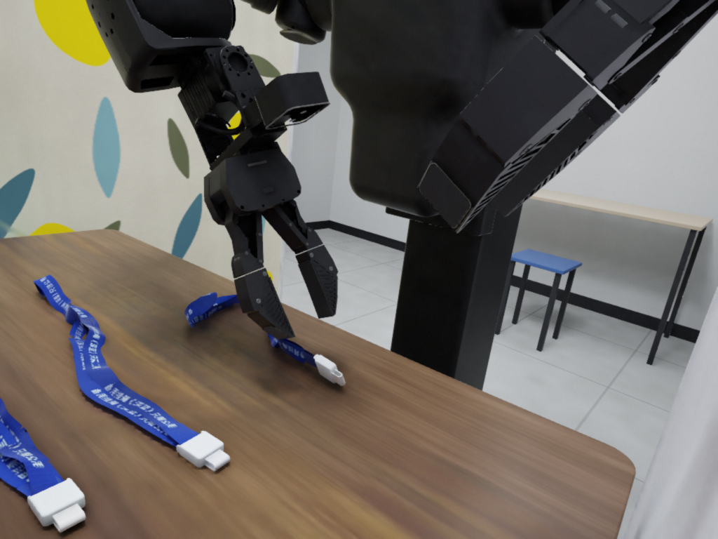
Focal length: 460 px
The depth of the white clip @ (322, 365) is 485 mm.
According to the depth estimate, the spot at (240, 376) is 489 mm from the camera.
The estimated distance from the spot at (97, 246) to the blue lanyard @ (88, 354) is 433 mm.
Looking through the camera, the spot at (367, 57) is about 621 mm away.
